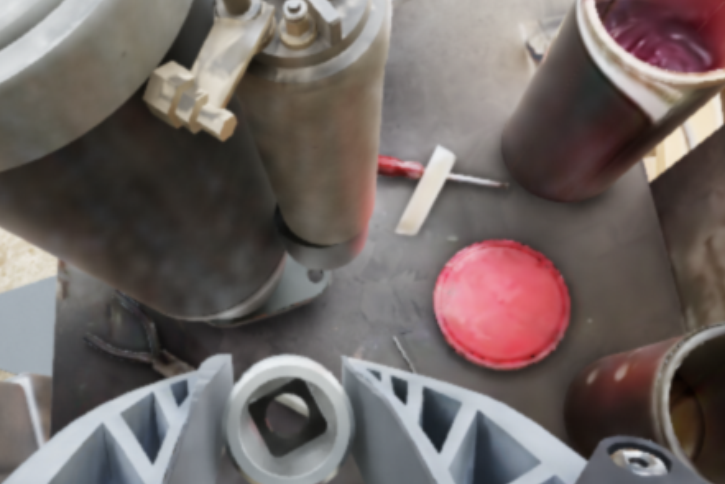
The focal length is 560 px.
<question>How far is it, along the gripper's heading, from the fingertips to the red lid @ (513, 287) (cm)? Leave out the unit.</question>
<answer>33.4</answer>
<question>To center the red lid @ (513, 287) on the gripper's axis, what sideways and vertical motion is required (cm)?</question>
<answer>20.2 right, 8.5 down</answer>
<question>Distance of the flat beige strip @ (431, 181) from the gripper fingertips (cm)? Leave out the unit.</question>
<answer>41.4</answer>
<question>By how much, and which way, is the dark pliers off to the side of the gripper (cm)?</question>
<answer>10.0 left</answer>
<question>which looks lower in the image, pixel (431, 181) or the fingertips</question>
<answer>the fingertips</answer>
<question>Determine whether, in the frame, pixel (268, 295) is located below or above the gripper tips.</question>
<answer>above</answer>
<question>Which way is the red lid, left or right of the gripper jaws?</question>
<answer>right</answer>
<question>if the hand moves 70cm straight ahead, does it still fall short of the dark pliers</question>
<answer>no</answer>
